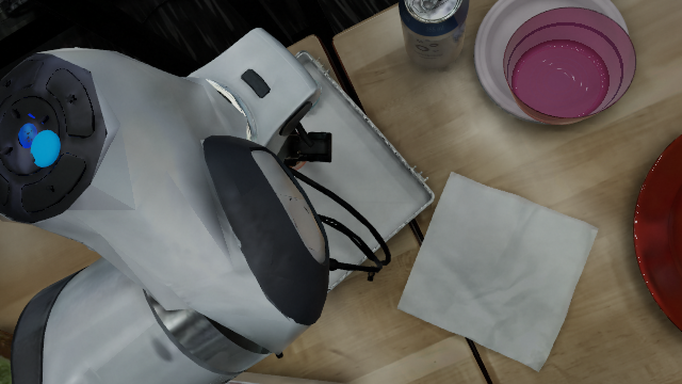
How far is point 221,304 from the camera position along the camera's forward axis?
21.3cm

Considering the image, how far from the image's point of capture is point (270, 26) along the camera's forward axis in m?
1.277

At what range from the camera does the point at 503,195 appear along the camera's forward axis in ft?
1.736

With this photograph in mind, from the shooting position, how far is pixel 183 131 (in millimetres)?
224

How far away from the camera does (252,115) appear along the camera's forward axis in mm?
319

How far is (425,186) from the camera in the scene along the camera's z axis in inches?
20.58

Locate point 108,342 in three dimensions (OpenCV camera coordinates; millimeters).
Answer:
(-109, 71, 226)

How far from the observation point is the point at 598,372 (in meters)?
0.504

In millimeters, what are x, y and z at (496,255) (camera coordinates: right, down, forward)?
(169, 69, 528)

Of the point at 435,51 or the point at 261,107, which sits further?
the point at 435,51

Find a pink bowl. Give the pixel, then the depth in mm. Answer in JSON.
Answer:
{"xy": [595, 58], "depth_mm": 507}

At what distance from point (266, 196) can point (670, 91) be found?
487 millimetres

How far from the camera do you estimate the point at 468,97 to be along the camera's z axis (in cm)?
54.9

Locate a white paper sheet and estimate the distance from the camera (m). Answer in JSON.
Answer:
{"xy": [465, 280], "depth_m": 0.534}

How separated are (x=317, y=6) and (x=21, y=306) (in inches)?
45.23

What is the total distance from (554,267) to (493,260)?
2.48 inches

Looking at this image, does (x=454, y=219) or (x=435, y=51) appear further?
(x=454, y=219)

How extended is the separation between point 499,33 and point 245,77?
33.4 centimetres

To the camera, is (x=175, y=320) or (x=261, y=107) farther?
(x=261, y=107)
